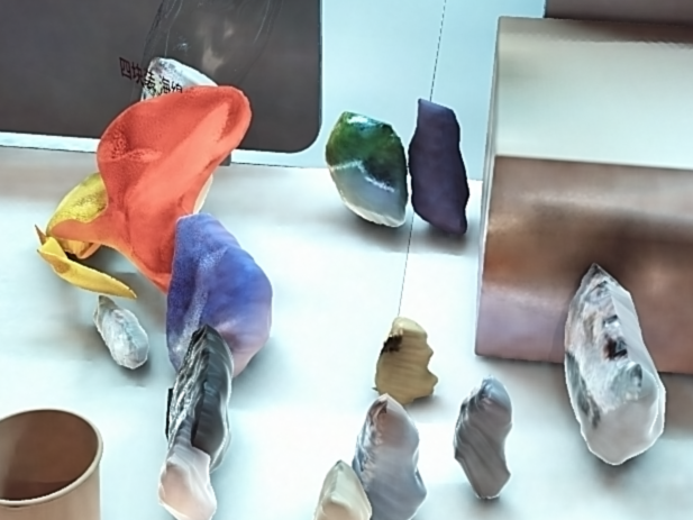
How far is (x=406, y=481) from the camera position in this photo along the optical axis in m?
0.607

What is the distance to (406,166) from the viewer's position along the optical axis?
922mm

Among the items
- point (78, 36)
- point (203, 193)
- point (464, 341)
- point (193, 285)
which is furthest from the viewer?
point (78, 36)

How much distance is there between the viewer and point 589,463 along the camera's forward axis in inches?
27.68

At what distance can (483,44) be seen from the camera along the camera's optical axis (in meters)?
1.346

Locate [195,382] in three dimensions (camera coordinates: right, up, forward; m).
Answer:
(-0.096, -0.079, 0.656)

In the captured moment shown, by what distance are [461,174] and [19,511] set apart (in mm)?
512

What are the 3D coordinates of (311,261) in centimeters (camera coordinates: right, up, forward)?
(-3.1, -0.1, 91.3)

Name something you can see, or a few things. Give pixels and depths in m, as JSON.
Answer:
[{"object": "clear plastic bag", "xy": [220, 19], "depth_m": 0.872}]

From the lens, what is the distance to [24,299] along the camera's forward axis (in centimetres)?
86.0

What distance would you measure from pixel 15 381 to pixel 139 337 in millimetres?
99

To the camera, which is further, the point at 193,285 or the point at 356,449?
the point at 193,285

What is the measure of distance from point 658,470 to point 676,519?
4.5cm

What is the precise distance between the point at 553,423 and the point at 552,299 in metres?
0.093

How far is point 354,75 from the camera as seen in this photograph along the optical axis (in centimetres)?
125.6

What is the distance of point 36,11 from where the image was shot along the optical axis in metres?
0.990

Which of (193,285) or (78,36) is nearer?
(193,285)

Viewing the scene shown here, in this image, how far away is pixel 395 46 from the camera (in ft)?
4.383
